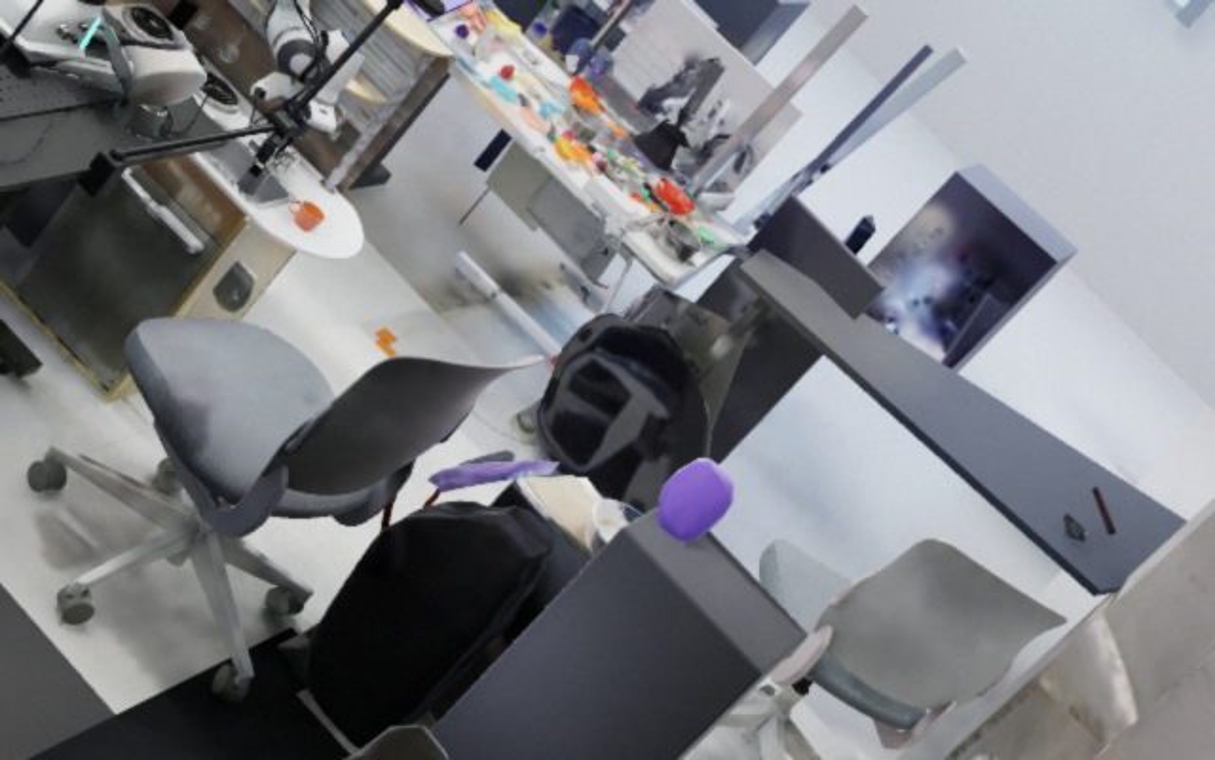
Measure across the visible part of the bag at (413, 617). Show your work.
Actual size ≈ 64.9 cm
Opposite edges: (340, 731), (515, 462)
Size in pixels = sqrt((515 - 340)^2 + (731 - 462)^2) = 321 px
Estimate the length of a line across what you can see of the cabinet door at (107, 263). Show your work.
Actual size ≈ 29.7 cm
Opposite edges: (62, 228), (168, 311)
Size in pixels = sqrt((168 - 62)^2 + (311 - 228)^2) = 135 px
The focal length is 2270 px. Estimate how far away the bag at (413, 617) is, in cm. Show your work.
Depth = focal length * actual size / size in pixels = 2270 * 64.9 / 321 = 459.0 cm
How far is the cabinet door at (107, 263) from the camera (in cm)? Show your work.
Depth = focal length * actual size / size in pixels = 2270 * 29.7 / 135 = 499.4 cm
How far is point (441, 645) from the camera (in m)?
4.38
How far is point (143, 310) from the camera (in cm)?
476.4
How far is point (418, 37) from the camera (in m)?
4.74
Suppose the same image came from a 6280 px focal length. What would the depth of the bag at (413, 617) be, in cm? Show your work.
Depth = focal length * actual size / size in pixels = 6280 * 64.9 / 321 = 1269.7 cm
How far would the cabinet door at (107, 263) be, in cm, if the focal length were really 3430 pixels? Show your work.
Depth = focal length * actual size / size in pixels = 3430 * 29.7 / 135 = 754.6 cm
